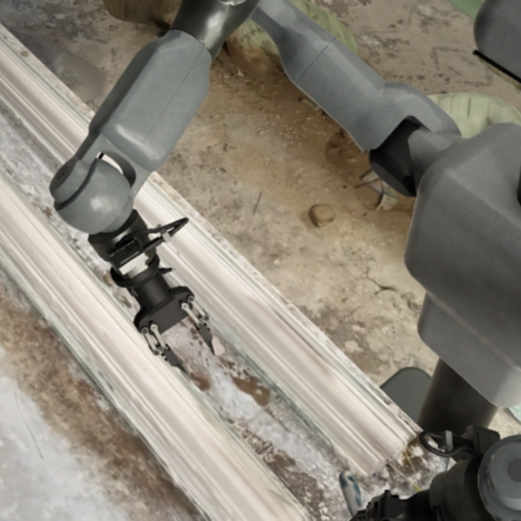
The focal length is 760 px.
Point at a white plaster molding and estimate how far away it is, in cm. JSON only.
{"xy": [203, 441], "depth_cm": 124.6}
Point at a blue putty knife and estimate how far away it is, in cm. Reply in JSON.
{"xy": [353, 503], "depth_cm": 97.4}
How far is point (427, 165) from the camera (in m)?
1.03
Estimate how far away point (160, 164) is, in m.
0.99
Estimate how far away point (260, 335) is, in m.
1.39
